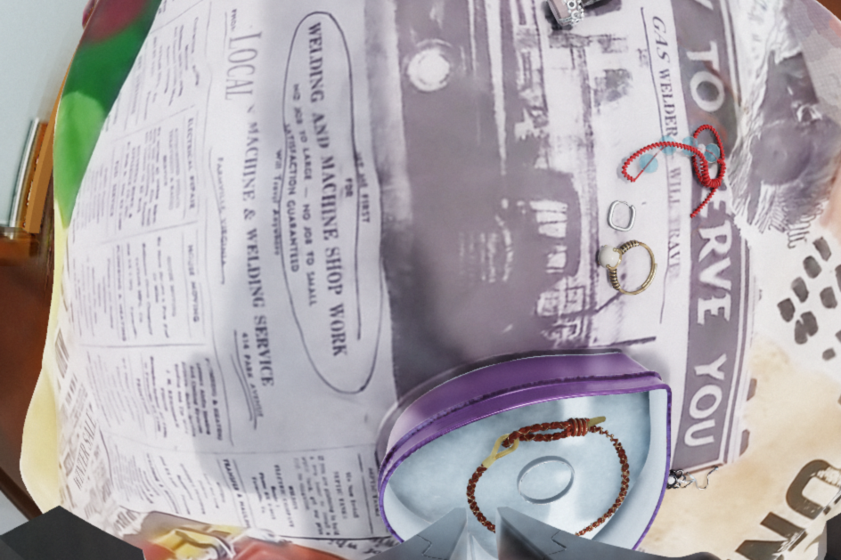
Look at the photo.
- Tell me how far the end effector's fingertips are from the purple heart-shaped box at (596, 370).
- Something like 6.2 centimetres.
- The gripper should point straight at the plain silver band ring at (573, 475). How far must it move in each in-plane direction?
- I'd say 3.4 centimetres to the right and 0.6 centimetres up.
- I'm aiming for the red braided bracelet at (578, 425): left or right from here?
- Right for the red braided bracelet at (578, 425).
